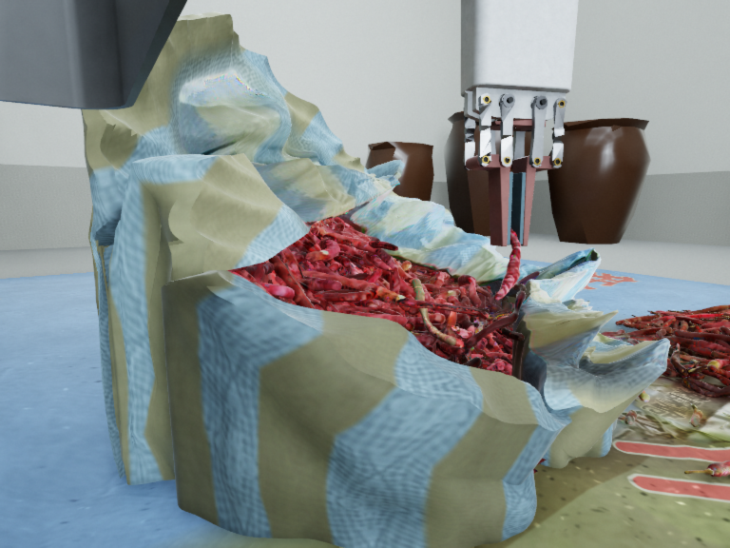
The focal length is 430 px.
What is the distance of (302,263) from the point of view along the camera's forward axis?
1.325 ft

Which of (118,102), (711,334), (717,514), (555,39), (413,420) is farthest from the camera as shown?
(711,334)

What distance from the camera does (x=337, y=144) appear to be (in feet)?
1.849

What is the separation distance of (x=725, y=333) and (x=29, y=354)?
0.868 m

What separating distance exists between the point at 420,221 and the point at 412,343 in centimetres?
40.1

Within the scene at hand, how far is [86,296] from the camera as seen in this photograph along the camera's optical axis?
88.7cm

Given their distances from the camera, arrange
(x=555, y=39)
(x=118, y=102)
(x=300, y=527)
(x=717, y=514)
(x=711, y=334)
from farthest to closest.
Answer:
(x=711, y=334)
(x=555, y=39)
(x=717, y=514)
(x=300, y=527)
(x=118, y=102)

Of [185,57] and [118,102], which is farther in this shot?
[185,57]

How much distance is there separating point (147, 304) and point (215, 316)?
8.3 cm

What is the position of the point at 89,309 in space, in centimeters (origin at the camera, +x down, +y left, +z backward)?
(6.5, 49.9, -77.6)

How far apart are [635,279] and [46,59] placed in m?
1.276

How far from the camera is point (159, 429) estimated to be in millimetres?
285

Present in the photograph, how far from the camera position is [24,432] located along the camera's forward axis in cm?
36.0

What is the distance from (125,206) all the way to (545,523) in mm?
319

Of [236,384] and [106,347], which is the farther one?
[106,347]

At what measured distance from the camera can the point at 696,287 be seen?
995mm

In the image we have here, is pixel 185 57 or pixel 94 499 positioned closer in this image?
pixel 94 499

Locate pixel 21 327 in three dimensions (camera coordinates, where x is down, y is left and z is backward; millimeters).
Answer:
(83, 532, -663)

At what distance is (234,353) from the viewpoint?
22.1cm

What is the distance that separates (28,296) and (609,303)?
3.863ft

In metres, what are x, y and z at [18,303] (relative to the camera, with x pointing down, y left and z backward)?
(0.056, 0.669, -0.827)

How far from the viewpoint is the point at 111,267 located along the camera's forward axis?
0.269 m

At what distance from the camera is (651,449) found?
33.8 cm
